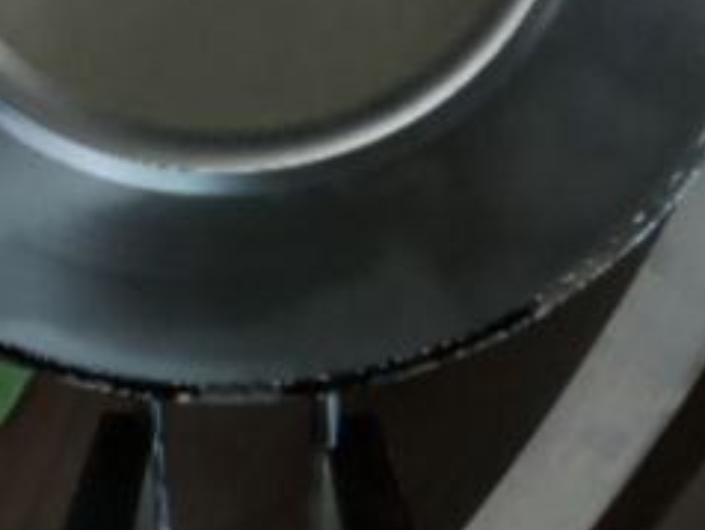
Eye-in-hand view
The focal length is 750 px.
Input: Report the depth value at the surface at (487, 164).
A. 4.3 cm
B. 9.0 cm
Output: B. 9.0 cm
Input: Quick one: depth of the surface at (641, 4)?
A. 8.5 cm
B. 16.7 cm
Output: A. 8.5 cm
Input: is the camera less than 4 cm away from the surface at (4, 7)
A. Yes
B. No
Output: B. No
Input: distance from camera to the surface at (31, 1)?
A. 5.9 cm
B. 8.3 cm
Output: B. 8.3 cm
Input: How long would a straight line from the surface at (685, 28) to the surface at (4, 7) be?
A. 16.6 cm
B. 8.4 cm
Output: B. 8.4 cm
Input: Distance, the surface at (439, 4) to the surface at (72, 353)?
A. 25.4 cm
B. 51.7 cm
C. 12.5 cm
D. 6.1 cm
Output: D. 6.1 cm
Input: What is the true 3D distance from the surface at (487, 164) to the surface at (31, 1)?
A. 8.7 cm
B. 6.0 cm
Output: B. 6.0 cm
